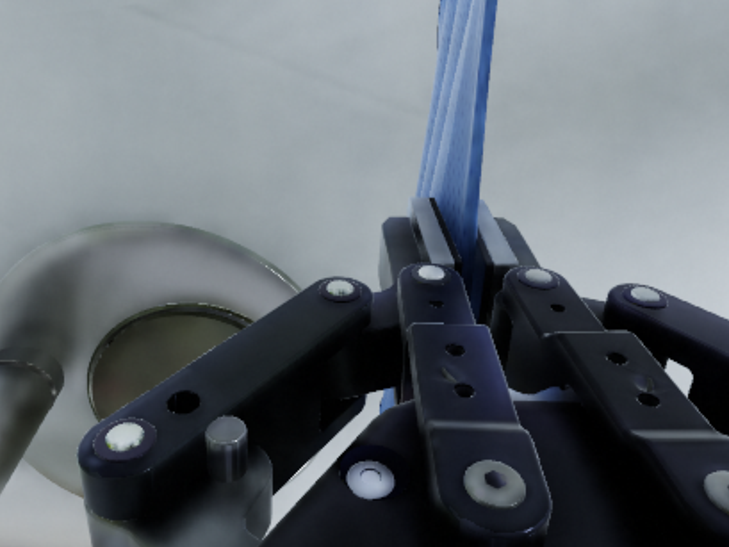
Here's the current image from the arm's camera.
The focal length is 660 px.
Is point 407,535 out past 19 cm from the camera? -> No.
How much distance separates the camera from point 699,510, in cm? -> It's 7.3 cm away.
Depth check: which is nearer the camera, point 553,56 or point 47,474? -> Point 553,56 is closer to the camera.
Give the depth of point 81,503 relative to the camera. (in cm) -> The depth is 44.8 cm.
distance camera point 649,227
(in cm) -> Around 37.0 cm.
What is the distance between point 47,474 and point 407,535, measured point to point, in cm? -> It's about 42.1 cm.
